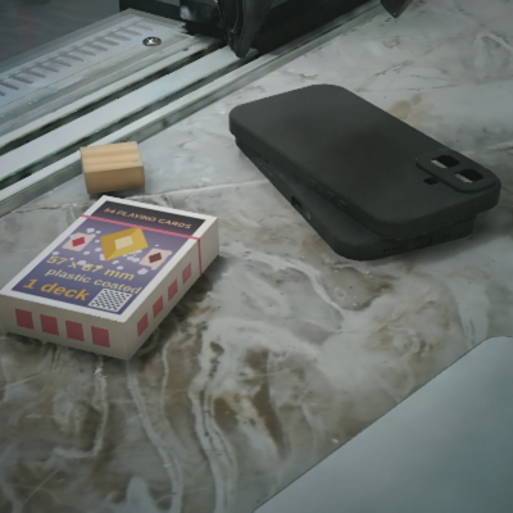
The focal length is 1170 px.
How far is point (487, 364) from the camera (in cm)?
44.5
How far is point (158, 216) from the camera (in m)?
0.54
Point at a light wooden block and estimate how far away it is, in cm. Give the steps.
Position in the image: (98, 172)
Endpoints: (82, 171), (143, 163)
Span in pixels = sqrt((143 - 82)^2 + (171 - 163)^2) = 62 px
True span ≈ 3.1 cm
Distance = focal length * true span / span in pixels = 1170 * 3.1 / 62 = 58.5 cm
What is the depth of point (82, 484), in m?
0.42
